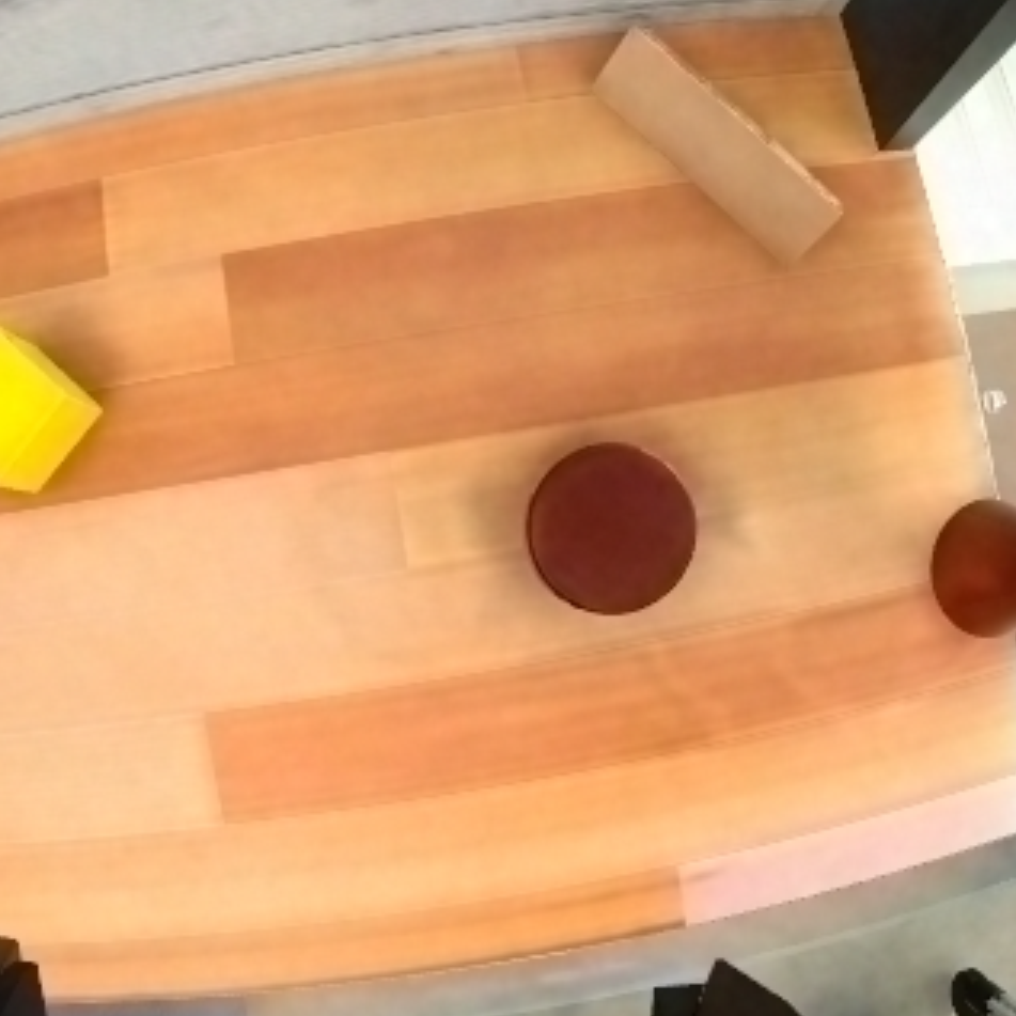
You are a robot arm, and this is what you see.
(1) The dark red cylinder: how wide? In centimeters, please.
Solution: 4.2 cm
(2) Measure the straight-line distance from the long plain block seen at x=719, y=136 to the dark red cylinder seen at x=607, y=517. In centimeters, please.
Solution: 10.5 cm
